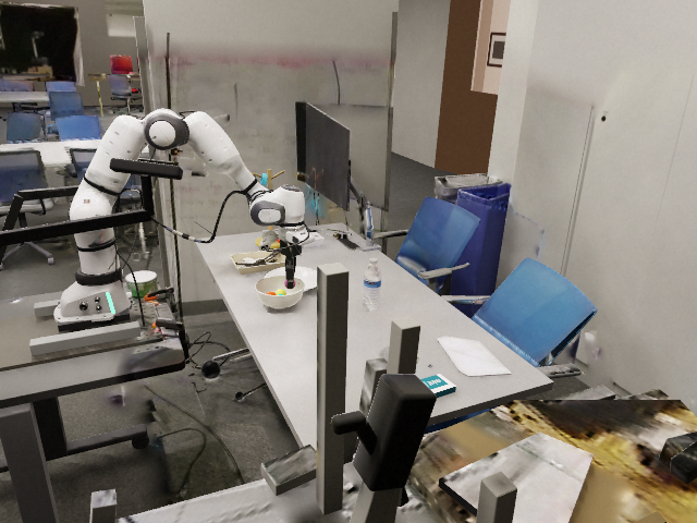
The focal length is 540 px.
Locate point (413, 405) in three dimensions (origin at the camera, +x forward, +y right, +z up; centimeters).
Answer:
(57.8, 6.9, -15.3)

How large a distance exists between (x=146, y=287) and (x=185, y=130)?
26.24 inches

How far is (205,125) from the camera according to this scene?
1.608 meters

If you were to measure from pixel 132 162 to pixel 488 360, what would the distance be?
3.719 feet

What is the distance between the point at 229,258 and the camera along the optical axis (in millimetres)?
2319

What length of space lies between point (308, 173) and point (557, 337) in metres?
1.916

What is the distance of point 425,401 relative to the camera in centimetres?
58.4

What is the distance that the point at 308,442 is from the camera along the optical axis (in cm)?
129.2

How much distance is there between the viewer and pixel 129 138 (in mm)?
1559

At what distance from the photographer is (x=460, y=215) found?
2632 millimetres

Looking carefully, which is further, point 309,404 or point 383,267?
point 383,267

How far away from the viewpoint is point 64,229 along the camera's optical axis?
123.1cm

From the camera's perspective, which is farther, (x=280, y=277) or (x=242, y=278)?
(x=242, y=278)

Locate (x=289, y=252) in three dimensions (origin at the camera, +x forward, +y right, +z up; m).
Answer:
(1.827, -0.199, 0.031)

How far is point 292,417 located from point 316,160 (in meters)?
1.919

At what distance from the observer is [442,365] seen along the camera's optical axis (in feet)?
5.309

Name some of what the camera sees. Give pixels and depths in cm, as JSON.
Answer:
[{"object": "chair", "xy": [425, 245], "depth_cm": 275.2}, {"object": "white napkin", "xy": [480, 364], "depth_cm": 162.0}, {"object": "clear plastic water bottle", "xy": [375, 289], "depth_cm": 186.9}]

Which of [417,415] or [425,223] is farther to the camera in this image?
[425,223]
